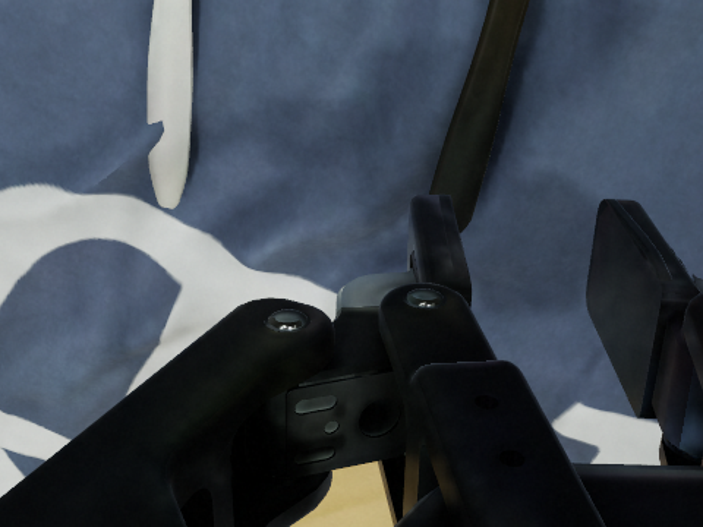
Would pixel (609,81) be farther from the viewpoint than pixel (609,417)?
Nope.
Calculate the distance from pixel (183,432) to the dark plastic utensil near (465,131). Reply in plain English.
From pixel (183,432) to the dark plastic utensil near (465,131) it is 13.0 cm.
Find out if the dark plastic utensil near (465,131) is farther than 40 cm from the camera
Nope.
